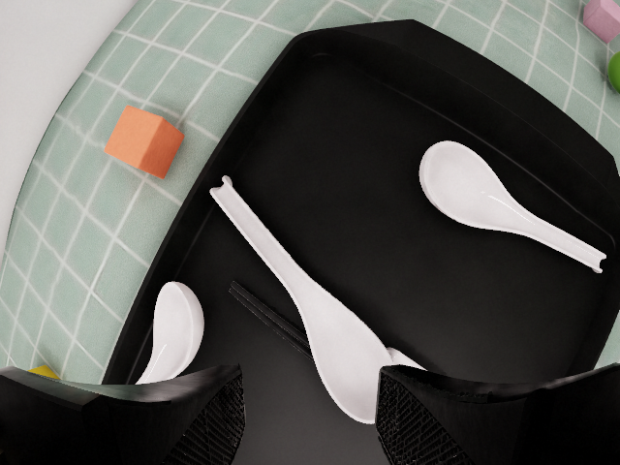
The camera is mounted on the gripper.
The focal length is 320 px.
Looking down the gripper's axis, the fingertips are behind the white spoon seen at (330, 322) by 8.3cm.
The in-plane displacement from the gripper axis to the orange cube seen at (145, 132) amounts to 9.6cm left and 11.7cm up.
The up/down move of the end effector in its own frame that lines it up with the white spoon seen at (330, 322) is 1.1cm up.
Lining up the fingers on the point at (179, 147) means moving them 8.7cm left and 11.9cm up.
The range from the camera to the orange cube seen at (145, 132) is 16.2cm.
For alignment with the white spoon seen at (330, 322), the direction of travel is right.
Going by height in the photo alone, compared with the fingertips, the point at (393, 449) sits lower.
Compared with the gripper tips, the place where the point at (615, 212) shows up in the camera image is higher.
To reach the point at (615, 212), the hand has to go right.
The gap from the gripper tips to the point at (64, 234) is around 22.8cm.
